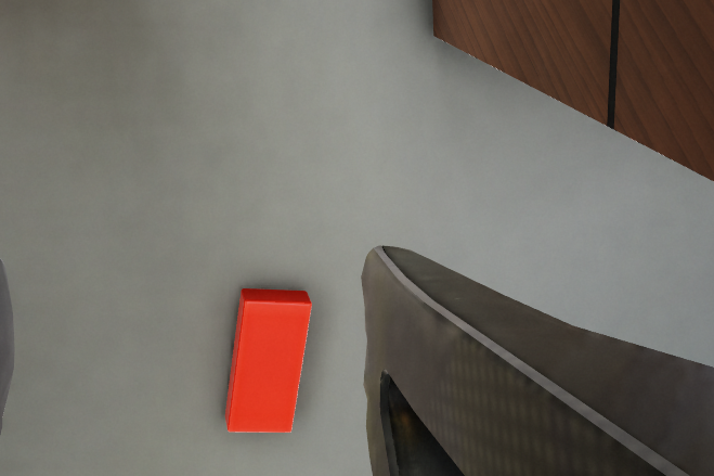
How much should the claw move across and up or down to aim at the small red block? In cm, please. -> right by 1.4 cm / down by 8.6 cm
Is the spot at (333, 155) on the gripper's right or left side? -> right
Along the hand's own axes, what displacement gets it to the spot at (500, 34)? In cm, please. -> right by 6.0 cm / up by 0.9 cm / forward by 8.5 cm
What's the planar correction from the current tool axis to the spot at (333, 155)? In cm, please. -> right by 3.1 cm / down by 3.3 cm
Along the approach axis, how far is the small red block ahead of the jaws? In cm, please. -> approx. 10.5 cm
